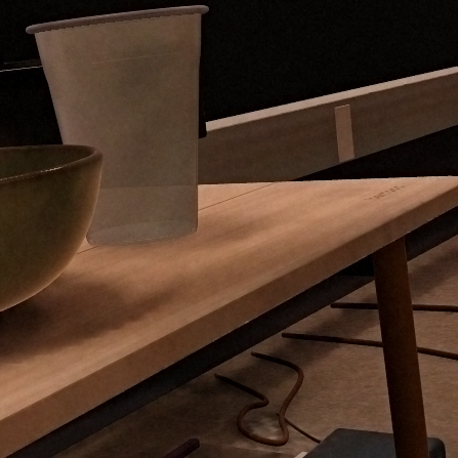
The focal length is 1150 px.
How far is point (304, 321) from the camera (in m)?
2.222
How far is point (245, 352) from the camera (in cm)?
204.8
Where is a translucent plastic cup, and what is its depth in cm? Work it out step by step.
Pixel: (131, 87)
Endpoints: (116, 13), (142, 244)
Apparent span = √((142 - 116)² + (244 - 13)²) = 232 px
Real span ≈ 12.7 cm
Depth = focal length × real span / apparent span = 1150 × 12.7 / 232 = 63.0 cm
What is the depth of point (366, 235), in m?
0.592
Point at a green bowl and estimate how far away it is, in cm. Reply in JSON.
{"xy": [9, 240], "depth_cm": 42.7}
